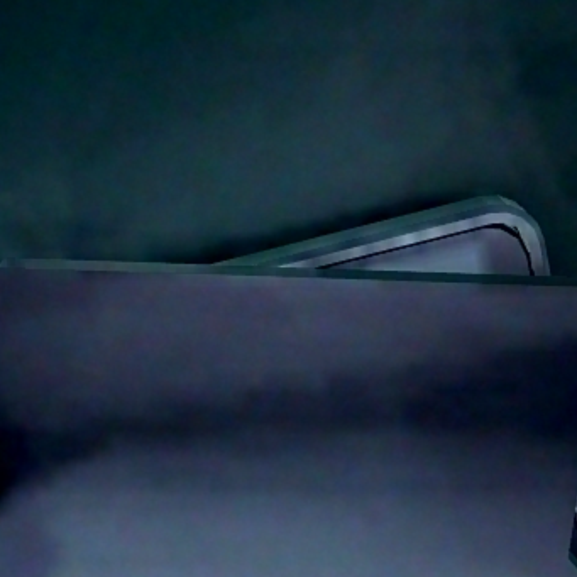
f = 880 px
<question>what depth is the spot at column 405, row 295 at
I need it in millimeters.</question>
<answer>72 millimeters</answer>
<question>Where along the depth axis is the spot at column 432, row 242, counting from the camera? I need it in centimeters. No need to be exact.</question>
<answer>9 centimeters</answer>
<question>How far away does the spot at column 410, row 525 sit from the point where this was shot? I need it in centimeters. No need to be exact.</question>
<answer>8 centimeters</answer>
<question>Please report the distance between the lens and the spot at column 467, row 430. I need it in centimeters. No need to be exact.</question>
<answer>8 centimeters</answer>
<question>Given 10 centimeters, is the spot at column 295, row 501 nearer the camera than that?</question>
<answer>yes</answer>
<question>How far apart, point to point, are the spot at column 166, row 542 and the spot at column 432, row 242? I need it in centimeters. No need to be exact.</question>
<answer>4 centimeters</answer>
